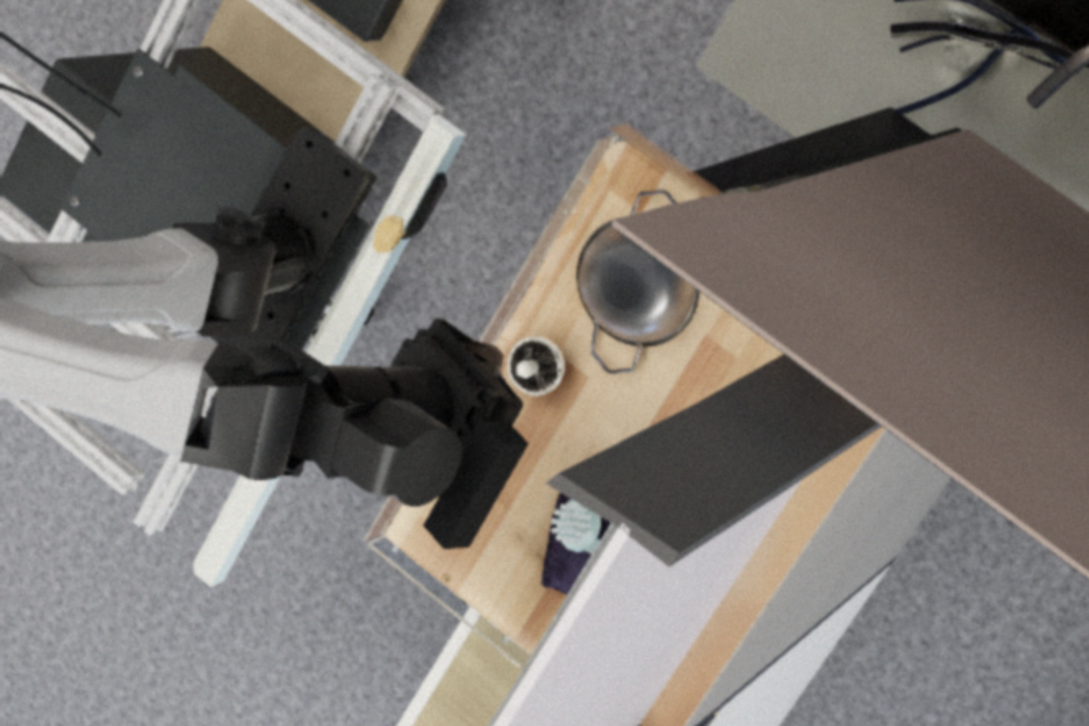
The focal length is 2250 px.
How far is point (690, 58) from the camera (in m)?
2.302
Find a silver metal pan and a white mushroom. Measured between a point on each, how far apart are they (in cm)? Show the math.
Silver metal pan: at (652, 299), depth ≈ 166.9 cm
White mushroom: at (533, 364), depth ≈ 171.2 cm
Offset across the image ≈ 10.3 cm
Depth offset = 171.2 − 166.9 = 4.3 cm
Total distance = √(offset across the image² + depth offset²) = √(10.3² + 4.3²) = 11.2 cm
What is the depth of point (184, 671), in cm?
269.0
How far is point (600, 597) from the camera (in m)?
1.319
